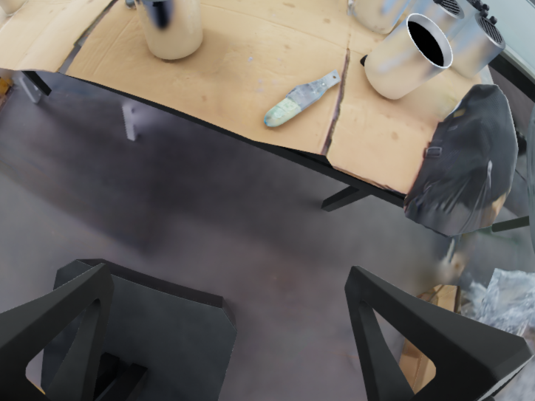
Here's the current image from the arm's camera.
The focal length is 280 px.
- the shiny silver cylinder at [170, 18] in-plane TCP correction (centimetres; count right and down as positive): (-7, -13)
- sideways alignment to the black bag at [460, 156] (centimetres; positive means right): 30
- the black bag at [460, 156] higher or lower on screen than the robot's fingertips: higher
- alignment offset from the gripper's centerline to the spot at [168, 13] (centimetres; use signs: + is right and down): (-7, -14)
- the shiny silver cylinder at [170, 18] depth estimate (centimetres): 29
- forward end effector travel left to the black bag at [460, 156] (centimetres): 18
